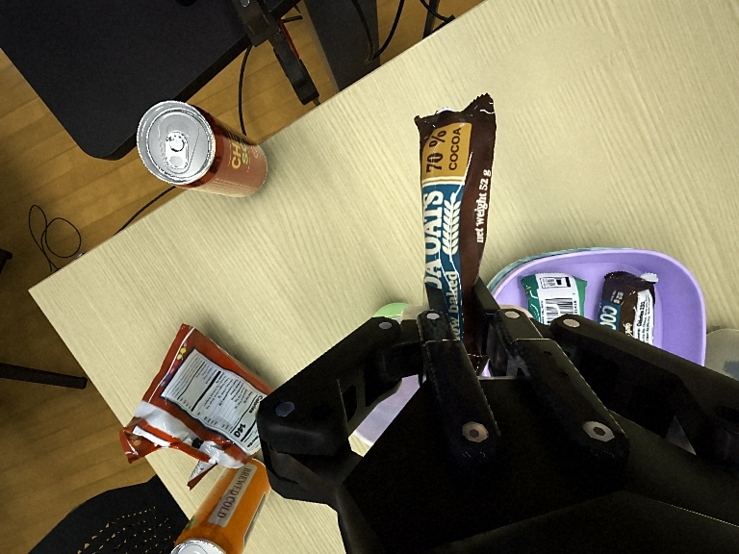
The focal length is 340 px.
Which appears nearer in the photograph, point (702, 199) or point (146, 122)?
point (146, 122)

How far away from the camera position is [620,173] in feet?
1.03

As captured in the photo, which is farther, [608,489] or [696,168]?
[696,168]

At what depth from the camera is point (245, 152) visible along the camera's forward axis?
27.4 cm

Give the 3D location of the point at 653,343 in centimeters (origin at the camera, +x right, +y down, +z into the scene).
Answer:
(26.4, 6.2, 31.5)

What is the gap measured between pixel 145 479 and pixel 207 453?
1291mm

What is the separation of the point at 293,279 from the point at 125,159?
1.05 meters

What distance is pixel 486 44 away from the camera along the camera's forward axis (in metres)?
0.30

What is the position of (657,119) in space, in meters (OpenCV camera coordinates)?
(0.261, -0.142, 0.306)

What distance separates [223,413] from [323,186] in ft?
0.77

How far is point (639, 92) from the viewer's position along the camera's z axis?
303 millimetres

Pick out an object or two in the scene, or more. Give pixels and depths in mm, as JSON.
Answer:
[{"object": "red candy bag", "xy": [187, 385], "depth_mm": 308}, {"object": "snack bar", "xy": [457, 217], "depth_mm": 150}, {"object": "dark red soda can", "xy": [194, 146], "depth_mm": 231}]

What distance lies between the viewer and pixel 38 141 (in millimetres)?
1064

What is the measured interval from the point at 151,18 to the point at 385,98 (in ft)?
0.68

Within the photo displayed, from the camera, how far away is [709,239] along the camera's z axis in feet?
1.05

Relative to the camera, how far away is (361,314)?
0.35m

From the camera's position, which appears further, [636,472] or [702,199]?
[702,199]

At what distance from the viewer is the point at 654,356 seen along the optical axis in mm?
98
